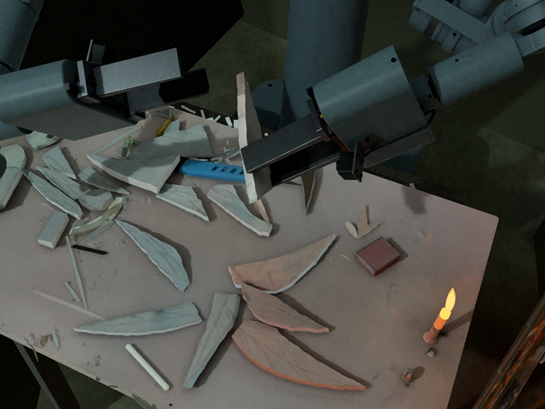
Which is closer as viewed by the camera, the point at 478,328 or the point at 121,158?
the point at 121,158

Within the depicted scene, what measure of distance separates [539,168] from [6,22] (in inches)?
69.83

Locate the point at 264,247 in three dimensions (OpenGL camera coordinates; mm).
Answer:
(-12, -62, -852)

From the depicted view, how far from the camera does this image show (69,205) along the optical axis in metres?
0.88

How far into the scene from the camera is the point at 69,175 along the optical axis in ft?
3.04

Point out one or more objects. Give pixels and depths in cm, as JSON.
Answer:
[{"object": "long pinkish-orange leaf", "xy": [281, 276], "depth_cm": 80.6}, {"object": "dark red matchbox", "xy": [373, 261], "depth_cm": 82.4}, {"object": "v-shaped shard", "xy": [361, 226], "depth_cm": 87.9}, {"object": "orange-brown leaf-shaped fragment", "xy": [278, 358], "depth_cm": 72.6}]

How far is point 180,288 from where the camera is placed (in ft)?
2.62

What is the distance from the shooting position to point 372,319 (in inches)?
30.74

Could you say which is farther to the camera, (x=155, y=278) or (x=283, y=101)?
(x=283, y=101)

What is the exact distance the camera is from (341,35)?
1189 millimetres

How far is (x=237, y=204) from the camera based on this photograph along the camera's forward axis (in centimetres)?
88.9

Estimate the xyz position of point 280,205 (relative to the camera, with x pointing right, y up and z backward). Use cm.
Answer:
(1.3, -0.1, -90.7)

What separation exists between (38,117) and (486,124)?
73.83 inches

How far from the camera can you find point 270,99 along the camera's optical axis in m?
1.67

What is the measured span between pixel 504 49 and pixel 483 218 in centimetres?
40.1

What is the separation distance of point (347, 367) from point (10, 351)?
94.5 cm

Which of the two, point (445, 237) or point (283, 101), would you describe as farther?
point (283, 101)

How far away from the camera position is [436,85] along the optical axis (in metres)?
0.57
